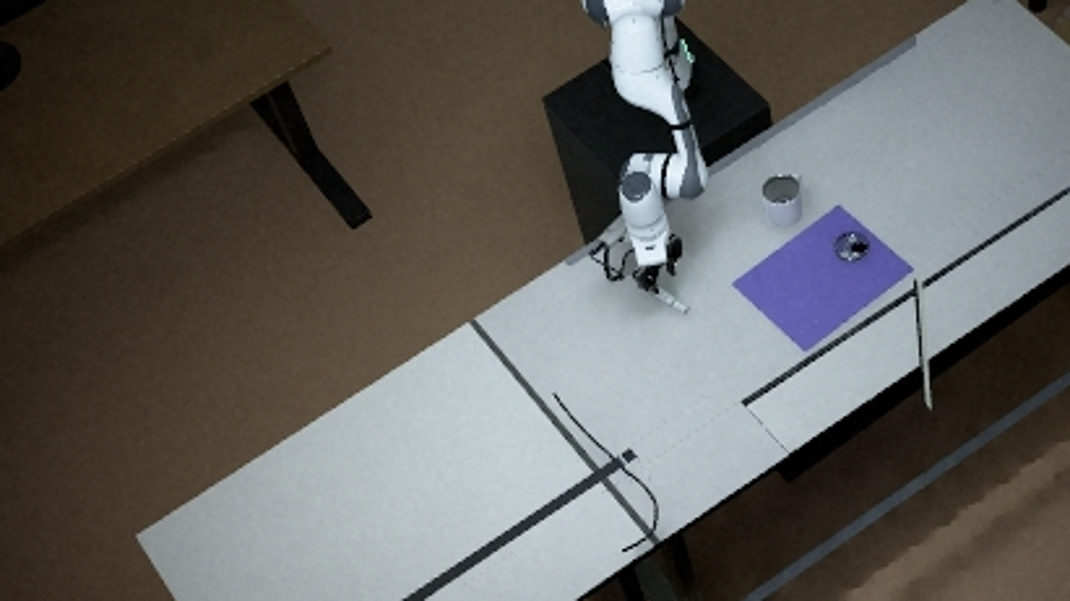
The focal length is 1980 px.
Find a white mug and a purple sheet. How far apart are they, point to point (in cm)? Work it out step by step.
White mug: pixel (779, 204), depth: about 452.4 cm
Purple sheet: pixel (779, 290), depth: about 449.2 cm
Offset in the image plane: about 19.5 cm
Depth offset = 452.4 - 449.2 = 3.2 cm
Straight-line distance = sqrt(offset in the image plane^2 + depth offset^2) = sqrt(19.5^2 + 3.2^2) = 19.8 cm
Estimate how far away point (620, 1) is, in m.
4.168
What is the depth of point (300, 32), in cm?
514.7
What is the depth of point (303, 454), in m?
4.413
